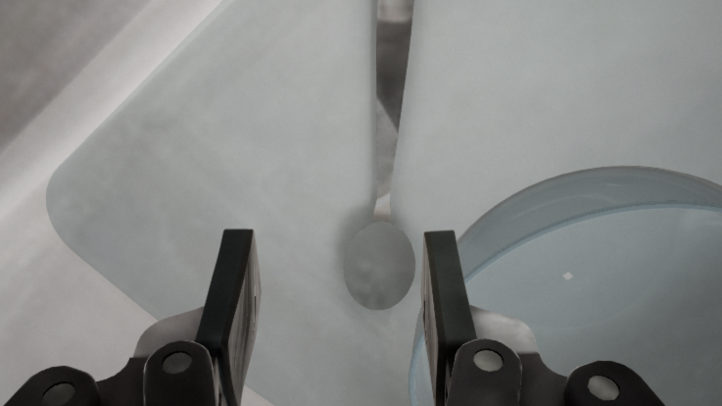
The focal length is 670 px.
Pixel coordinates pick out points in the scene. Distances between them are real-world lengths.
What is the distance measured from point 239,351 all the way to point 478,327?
0.161 ft

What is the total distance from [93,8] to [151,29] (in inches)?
1.95

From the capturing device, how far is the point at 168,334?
13.1cm

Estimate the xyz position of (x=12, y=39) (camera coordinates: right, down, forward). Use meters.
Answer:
(-0.044, -0.020, 0.084)

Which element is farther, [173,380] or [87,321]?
[87,321]

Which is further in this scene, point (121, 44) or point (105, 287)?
point (105, 287)

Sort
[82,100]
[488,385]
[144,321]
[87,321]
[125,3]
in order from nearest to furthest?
[125,3] → [488,385] → [82,100] → [87,321] → [144,321]

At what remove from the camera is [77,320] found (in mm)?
234

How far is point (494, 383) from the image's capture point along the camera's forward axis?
11.3 centimetres

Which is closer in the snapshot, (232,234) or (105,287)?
(232,234)

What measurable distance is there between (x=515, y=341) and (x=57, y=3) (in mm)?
96

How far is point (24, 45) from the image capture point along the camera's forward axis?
0.278 feet

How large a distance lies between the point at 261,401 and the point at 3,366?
0.364 feet

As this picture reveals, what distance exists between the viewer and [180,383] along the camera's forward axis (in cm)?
11.4

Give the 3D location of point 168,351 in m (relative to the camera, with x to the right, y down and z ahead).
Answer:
(-0.034, 0.026, 0.120)

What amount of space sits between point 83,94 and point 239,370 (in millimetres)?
63

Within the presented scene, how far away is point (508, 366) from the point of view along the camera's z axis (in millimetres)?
116

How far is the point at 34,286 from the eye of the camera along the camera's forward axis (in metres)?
0.225

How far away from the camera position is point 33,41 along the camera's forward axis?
0.084 meters

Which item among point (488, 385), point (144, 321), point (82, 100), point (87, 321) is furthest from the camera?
point (144, 321)

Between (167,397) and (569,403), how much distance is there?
0.220 feet

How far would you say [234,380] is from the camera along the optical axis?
0.135 meters

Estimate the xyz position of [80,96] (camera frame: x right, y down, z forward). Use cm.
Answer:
(-5.4, -2.1, 13.0)
